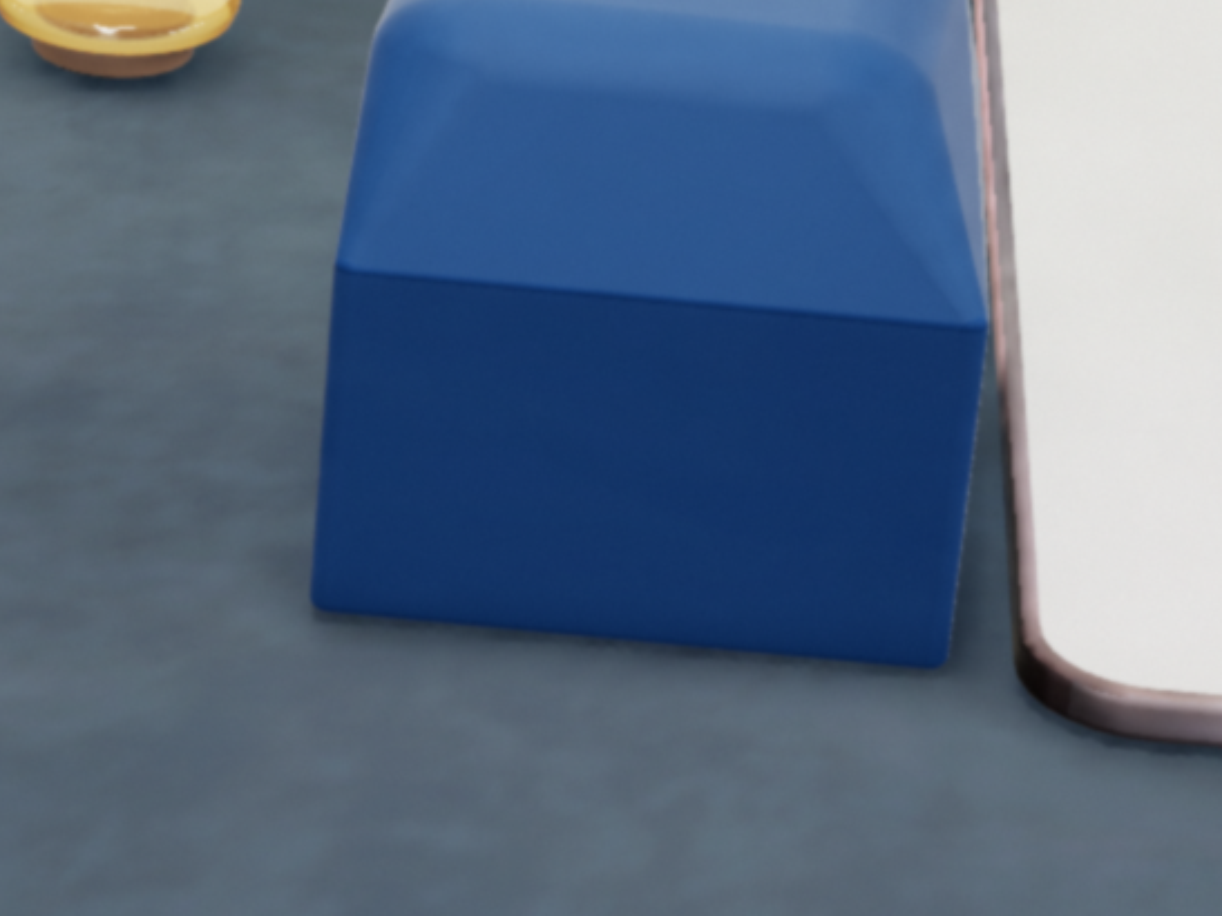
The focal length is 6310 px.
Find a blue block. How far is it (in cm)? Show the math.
Pixel: (602, 92)
Opposite edges: (339, 229), (987, 290)
Apparent span = sqrt((987 - 339)^2 + (290 - 229)^2) = 651 px
Actual span ≈ 6.3 cm
Depth = focal length * actual span / apparent span = 6310 * 6.3 / 651 = 61.1 cm
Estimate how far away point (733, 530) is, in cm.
61.6
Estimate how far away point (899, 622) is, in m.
0.619
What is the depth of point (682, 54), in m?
0.610
